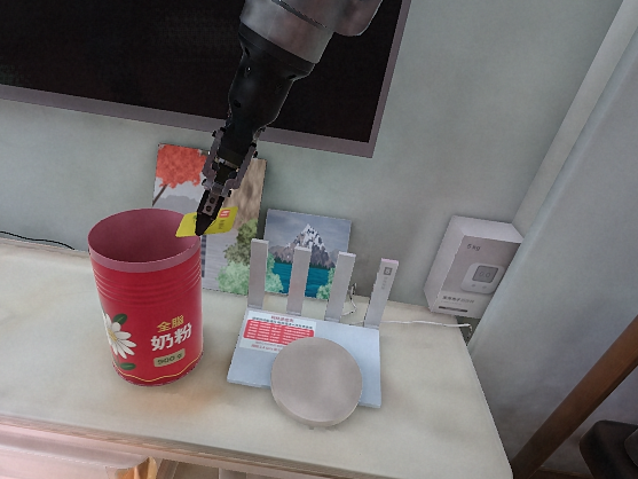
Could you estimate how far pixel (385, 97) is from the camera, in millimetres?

Its depth is about 516 mm.

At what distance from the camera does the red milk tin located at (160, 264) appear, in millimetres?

Estimated at 405 mm.

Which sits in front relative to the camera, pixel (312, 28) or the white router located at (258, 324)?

The closer one is pixel (312, 28).

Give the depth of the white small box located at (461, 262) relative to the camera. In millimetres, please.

Looks like 680 mm.

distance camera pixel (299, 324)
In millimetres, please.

610 mm, roughly.

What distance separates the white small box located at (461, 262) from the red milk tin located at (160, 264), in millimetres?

506 mm

